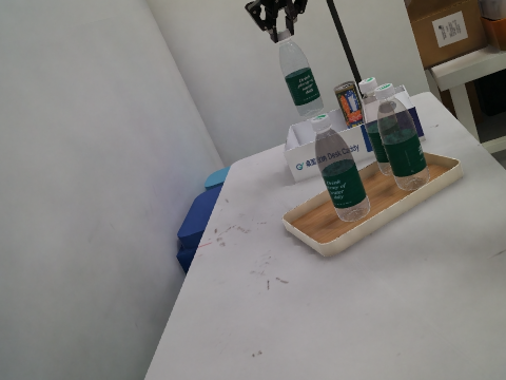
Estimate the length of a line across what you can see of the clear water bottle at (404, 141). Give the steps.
True span ≈ 5.9 cm
Edges: (384, 148), (418, 137)
Apparent span = √((418 - 384)² + (148 - 137)²) = 36 px
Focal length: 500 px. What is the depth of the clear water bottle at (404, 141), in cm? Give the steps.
Distance from the camera = focal length × true span / apparent span = 500 × 5.9 / 36 = 81.9 cm
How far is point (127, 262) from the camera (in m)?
1.042
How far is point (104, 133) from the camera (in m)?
1.131
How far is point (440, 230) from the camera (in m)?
0.752
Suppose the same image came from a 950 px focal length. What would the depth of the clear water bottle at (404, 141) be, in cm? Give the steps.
Distance from the camera = focal length × true span / apparent span = 950 × 5.9 / 36 = 155.7 cm
